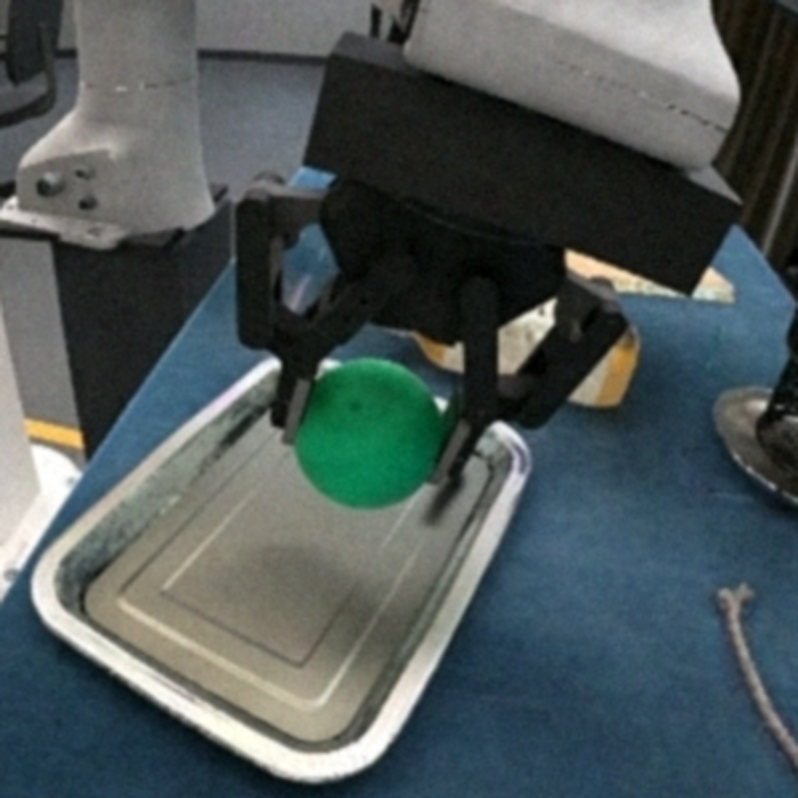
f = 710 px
- Determine whether the green ball is wider than 0.037 metres. Yes or no?
- Yes
